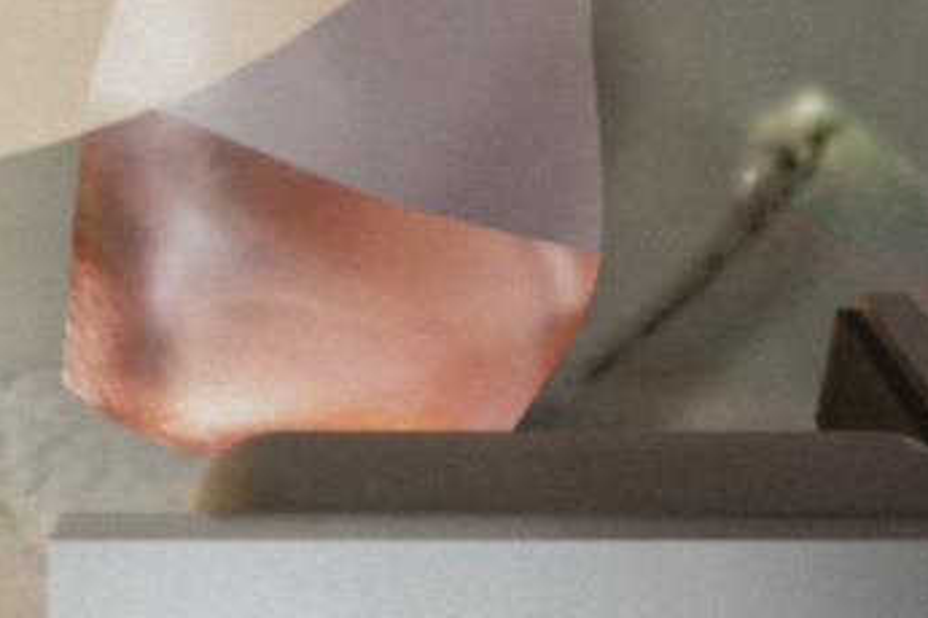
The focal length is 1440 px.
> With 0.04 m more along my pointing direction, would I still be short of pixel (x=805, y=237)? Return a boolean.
true
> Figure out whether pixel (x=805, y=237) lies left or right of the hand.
right
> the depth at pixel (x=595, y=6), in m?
about 0.22 m
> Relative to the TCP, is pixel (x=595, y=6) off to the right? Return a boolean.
true
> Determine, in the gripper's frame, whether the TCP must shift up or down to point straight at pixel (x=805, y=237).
down
